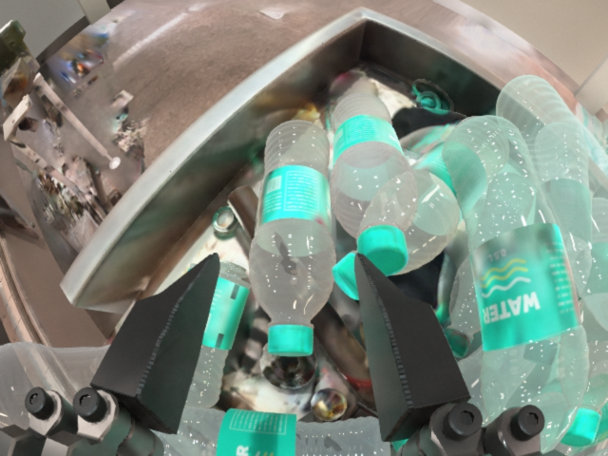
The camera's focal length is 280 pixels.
The horizontal offset in the image from the tool tip to the surface at (261,196) is 2.8 centimetres to the left.
The horizontal offset in the image from the tool tip to the surface at (40,294) is 36.2 centimetres to the left.
From the fingertips, the distance to the bottle seen at (292,271) comes to 8.0 centimetres.
The distance from the fingertips to the surface at (239,179) is 22.8 centimetres.
Counting only the direction the gripper points, the surface at (40,294) is ahead of the jaw tips by 9.8 centimetres.
